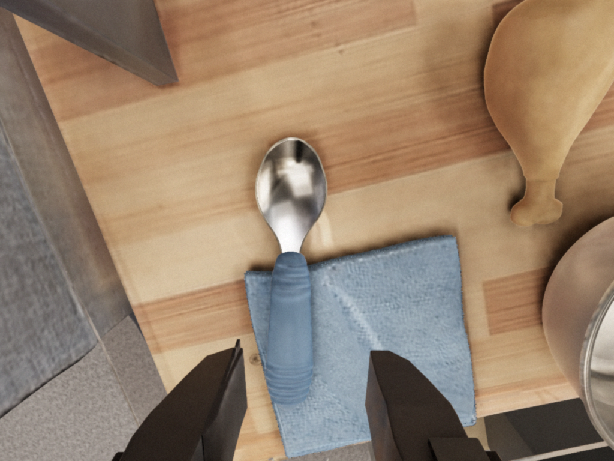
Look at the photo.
Distance of the spoon at pixel (301, 174) from the lens? Measure in cm.
15.0 cm.
Depth-wise, the point at (432, 423) or the point at (261, 108): which comes first?
The point at (432, 423).
Depth comparison between the point at (223, 68) and the point at (144, 271): which is farther?
The point at (144, 271).
What's the camera depth reading for the point at (479, 148)? Measure in cm.
14.9 cm.
Give me the range from the camera to the point at (399, 206). Measure in cm.
15.6 cm.
Along the viewing direction, how far away is the point at (120, 123)? Measure in cm.
14.8 cm.
